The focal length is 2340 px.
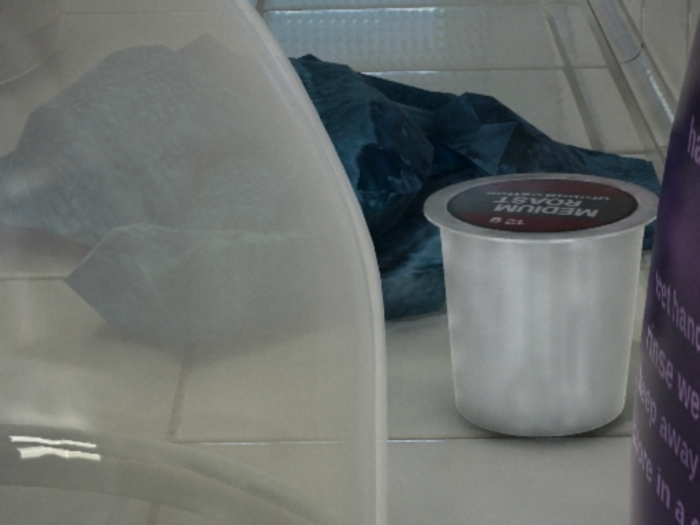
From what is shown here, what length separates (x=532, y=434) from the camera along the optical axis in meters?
0.484

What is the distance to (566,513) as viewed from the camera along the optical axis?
449 millimetres

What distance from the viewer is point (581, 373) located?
18.87 inches

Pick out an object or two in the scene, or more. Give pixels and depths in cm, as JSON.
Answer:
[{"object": "coffee pod", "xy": [573, 254], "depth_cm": 46.8}]

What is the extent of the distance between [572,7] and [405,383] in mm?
415

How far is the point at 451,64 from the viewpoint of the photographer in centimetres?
81.5

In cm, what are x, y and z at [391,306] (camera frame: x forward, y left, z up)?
(55.5, -1.0, -1.1)

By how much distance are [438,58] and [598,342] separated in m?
0.359

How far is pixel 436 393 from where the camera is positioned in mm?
512

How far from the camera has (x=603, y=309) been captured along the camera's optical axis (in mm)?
476

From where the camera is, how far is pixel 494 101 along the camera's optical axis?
2.075ft

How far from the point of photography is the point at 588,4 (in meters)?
0.912

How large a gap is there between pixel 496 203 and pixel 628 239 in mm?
30

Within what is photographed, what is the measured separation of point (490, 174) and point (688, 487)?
37.8cm

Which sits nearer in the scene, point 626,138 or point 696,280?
point 696,280

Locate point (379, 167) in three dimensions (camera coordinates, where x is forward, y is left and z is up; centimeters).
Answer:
(56.9, -0.7, 2.3)

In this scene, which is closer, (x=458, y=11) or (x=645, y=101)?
(x=645, y=101)

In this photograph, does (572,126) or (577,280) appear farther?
(572,126)
